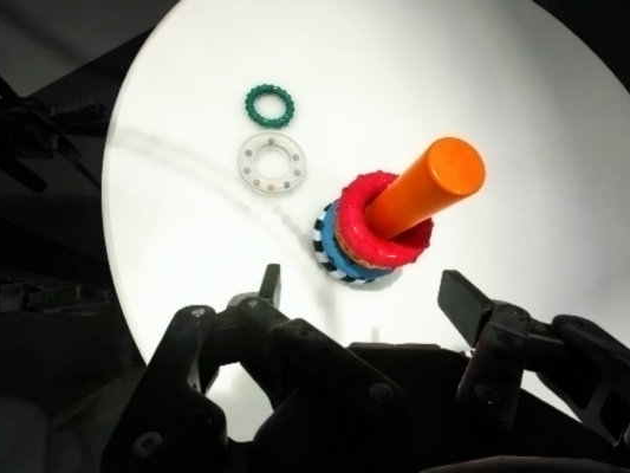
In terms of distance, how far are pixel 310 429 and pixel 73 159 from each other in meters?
0.570

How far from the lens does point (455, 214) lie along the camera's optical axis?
40.9 centimetres

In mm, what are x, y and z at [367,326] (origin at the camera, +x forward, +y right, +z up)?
(339, 59, -103)

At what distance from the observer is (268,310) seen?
0.348ft

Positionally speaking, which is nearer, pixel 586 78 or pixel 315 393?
pixel 315 393

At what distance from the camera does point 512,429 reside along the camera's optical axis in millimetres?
70

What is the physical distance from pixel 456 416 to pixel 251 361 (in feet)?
0.234

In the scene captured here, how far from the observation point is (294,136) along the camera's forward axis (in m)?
0.385

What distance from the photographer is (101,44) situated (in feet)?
4.808

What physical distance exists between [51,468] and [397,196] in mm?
1554

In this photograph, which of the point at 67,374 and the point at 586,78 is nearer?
the point at 586,78

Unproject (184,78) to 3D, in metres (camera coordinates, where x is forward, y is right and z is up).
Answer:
(0.371, -0.165, 0.200)

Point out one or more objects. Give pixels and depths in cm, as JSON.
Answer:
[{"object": "ribbed ring", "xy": [409, 252], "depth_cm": 26.2}, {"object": "clear ring", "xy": [248, 155], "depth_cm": 33.8}, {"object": "green ring", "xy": [255, 94], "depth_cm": 37.8}, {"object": "orange stand", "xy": [408, 198], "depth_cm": 20.6}]

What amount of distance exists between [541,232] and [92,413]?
151.2cm

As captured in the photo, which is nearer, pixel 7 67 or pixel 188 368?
pixel 188 368

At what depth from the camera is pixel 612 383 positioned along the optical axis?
3.52 inches

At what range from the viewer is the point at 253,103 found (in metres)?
0.377

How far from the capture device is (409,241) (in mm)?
265
